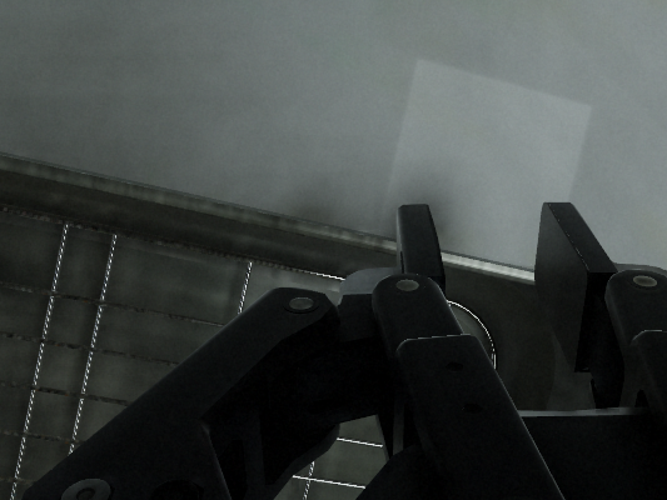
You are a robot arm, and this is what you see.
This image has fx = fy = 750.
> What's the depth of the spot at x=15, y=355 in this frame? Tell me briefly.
Depth: 44.2 cm.
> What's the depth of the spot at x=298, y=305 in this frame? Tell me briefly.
Depth: 12.0 cm.
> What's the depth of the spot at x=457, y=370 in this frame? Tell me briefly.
Depth: 9.8 cm.
